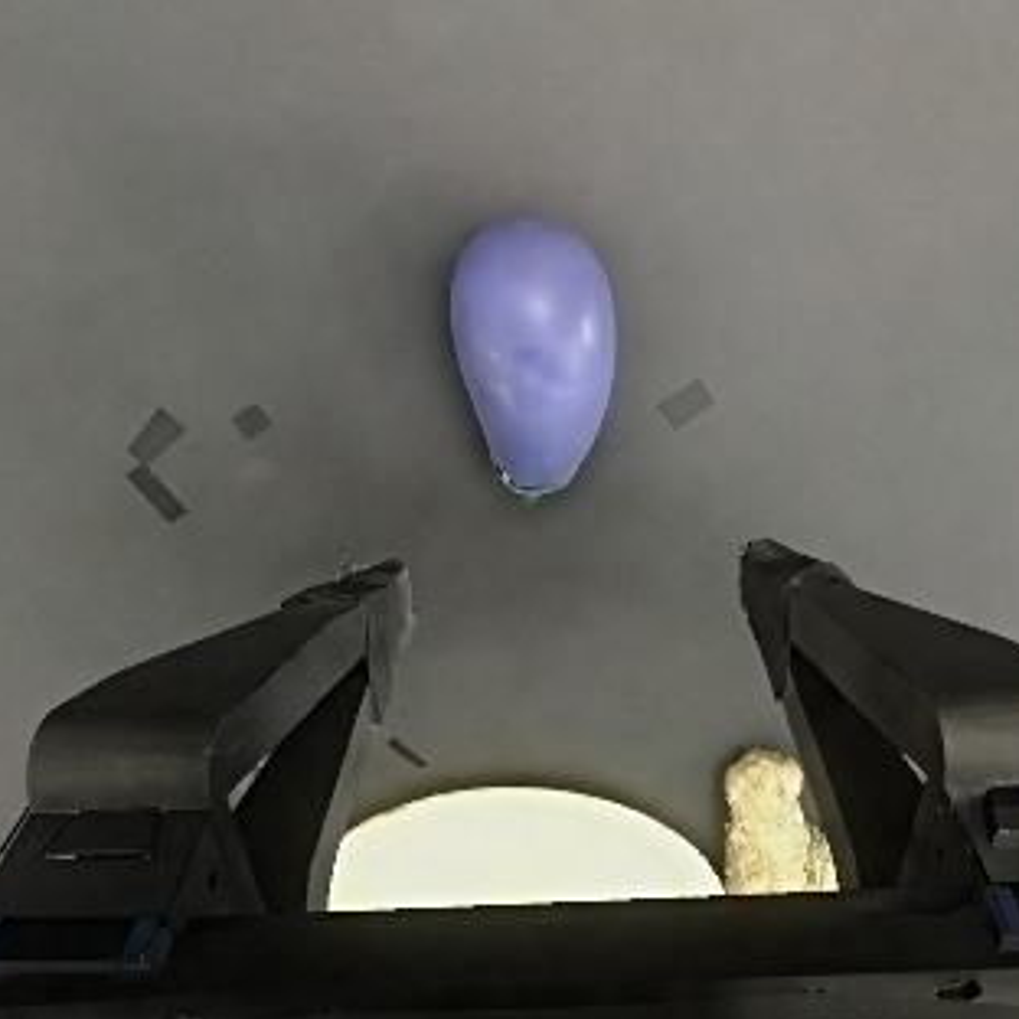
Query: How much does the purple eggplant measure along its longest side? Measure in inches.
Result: 2.5
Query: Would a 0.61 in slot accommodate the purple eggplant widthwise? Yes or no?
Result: No.
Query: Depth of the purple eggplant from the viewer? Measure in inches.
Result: 7.7
